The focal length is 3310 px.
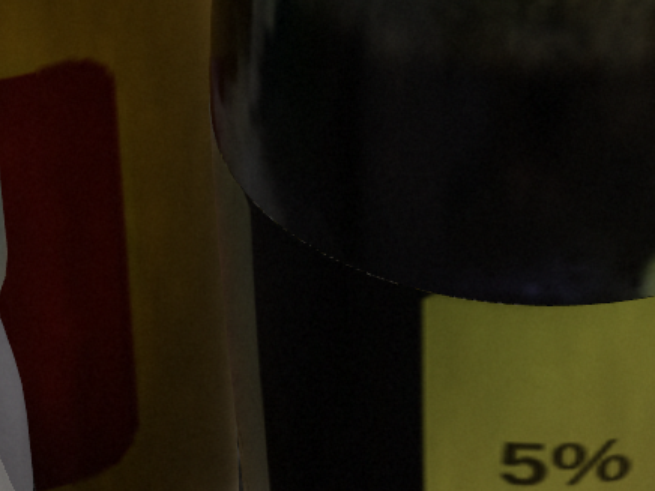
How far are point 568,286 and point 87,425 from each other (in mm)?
113

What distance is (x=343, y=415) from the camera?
13.44 inches

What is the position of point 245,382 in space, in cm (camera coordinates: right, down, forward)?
(-0.9, 1.5, 35.8)

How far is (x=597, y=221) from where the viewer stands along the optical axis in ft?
1.039

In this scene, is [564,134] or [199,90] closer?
[564,134]

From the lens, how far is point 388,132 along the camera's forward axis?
316mm

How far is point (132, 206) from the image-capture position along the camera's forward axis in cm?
40.3

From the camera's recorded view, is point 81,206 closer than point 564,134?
No

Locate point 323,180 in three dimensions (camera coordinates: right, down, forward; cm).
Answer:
(0.0, -0.6, 32.4)

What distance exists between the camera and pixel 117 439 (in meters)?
0.423

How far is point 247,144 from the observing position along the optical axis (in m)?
0.333

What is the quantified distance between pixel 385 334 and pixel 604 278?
0.024 m

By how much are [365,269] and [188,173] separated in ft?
0.286

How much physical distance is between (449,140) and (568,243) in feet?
0.052

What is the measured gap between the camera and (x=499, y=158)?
0.313 meters

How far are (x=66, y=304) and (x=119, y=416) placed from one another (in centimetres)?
2.2

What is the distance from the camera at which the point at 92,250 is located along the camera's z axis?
0.402 m

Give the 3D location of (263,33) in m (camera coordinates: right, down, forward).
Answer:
(-0.006, -0.021, 0.324)

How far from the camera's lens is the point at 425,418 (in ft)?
1.099
